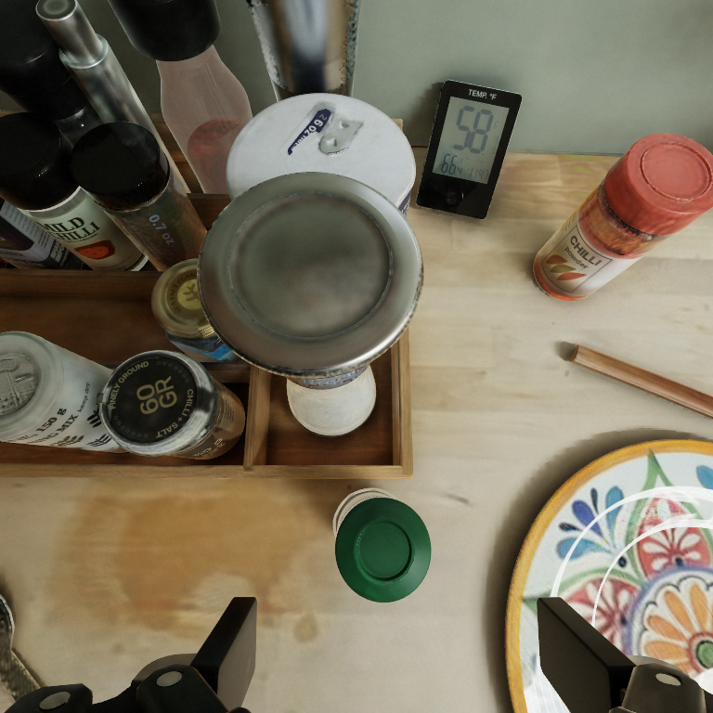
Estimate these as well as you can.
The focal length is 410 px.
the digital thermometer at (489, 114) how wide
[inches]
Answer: roughly 2.4 in
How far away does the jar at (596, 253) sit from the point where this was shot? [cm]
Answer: roughly 27.1 cm
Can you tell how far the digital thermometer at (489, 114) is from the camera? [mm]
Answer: roughly 307 mm
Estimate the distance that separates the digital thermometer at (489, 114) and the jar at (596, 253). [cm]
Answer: roughly 13.2 cm
